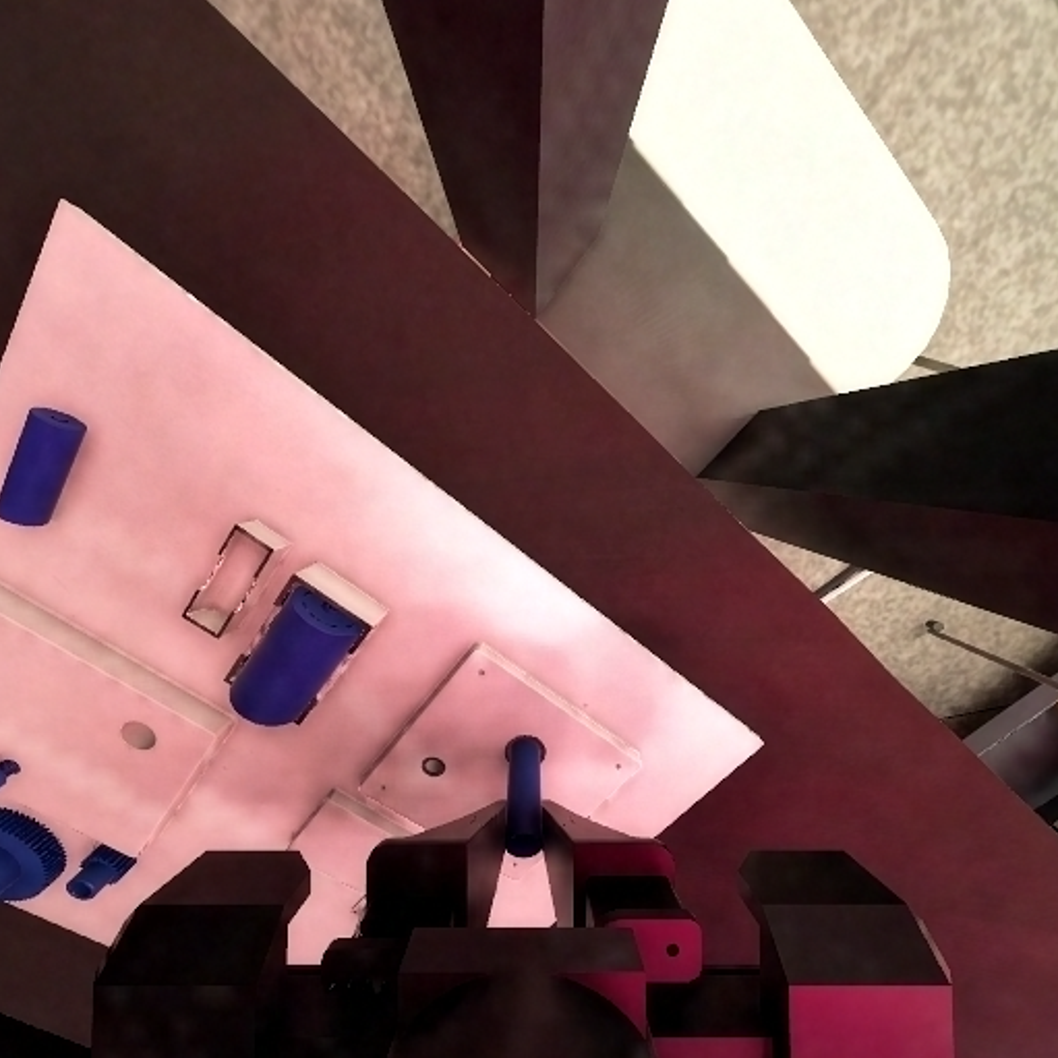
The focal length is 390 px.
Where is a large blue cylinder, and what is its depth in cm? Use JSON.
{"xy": [288, 682], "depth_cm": 16.3}
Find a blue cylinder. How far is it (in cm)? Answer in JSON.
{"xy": [520, 818], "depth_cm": 16.3}
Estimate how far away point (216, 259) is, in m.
0.15
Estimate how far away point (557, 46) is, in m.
0.21
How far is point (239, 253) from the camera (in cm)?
15.1
